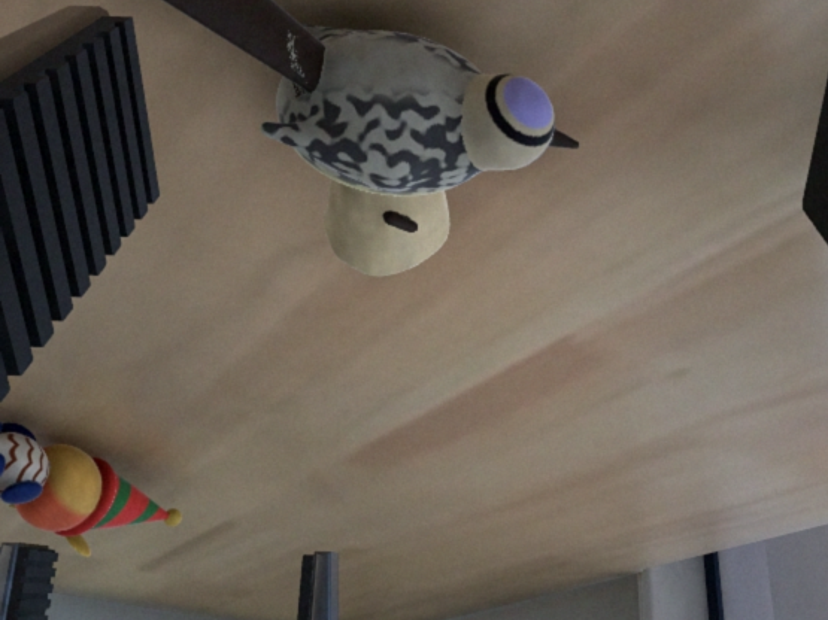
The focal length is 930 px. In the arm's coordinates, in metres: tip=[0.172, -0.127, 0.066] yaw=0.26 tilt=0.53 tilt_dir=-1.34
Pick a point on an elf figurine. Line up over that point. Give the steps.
Elf figurine: pixel (69, 477)
Spot straight below the gripper: above the image
Offset right in the image: about -0.149 m
Offset up in the image: about -0.253 m
Image right, in the arm's axes = (cos(yaw), sin(yaw)) = (cos(0.26), sin(0.26)) = (0.966, 0.257)
Image up, in the arm's axes = (-sin(yaw), cos(yaw)) = (-0.257, 0.966)
Move = offset right * image right + offset up * image up = -0.149 * (0.966, 0.257) + (-0.253) * (-0.257, 0.966) = (-0.079, -0.283) m
New position = tip + move = (0.172, -0.127) + (-0.079, -0.283) = (0.093, -0.410) m
Distance to move = sqrt((-0.079)^2 + (-0.283)^2) = 0.294 m
Already lined up (within 0.02 m)? 0.294 >= 0.02, so no
